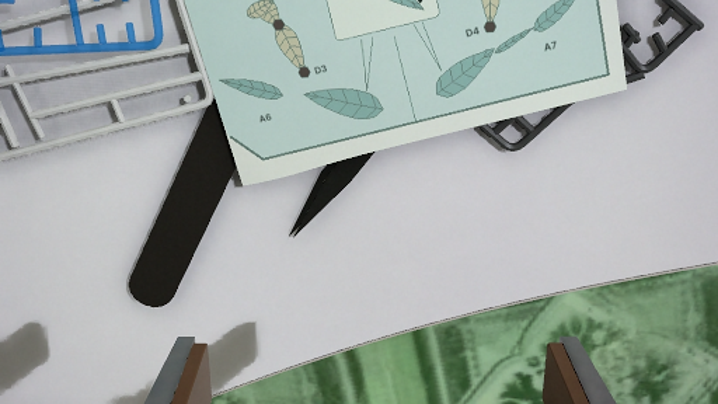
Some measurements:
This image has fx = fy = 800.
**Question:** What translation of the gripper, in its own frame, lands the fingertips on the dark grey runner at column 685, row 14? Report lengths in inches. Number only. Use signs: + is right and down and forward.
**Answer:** (+4.4, -2.3, +5.3)

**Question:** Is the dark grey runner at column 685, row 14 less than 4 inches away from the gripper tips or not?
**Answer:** No.

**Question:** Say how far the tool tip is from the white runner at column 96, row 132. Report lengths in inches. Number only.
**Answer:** 6.6

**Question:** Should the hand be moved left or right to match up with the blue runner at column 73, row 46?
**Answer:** left

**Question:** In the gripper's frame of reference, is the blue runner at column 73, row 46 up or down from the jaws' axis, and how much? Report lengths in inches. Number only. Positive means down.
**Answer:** -1.9

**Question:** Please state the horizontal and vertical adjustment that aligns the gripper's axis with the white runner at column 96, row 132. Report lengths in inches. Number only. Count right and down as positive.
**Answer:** (-4.0, -0.6)

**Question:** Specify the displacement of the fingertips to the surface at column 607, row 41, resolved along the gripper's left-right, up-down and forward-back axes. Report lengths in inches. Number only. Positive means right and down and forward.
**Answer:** (+3.3, -2.0, +5.2)

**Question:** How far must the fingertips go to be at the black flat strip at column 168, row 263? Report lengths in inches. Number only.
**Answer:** 6.4

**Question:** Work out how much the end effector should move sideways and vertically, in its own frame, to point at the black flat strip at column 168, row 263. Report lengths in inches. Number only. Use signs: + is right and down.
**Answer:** (-3.1, +1.5)

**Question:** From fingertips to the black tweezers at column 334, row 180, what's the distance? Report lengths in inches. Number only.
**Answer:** 5.4

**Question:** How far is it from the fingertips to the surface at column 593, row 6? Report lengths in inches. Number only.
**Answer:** 6.5

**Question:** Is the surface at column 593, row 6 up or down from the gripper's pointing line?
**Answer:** up

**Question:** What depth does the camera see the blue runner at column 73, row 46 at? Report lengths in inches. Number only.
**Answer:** 11.1

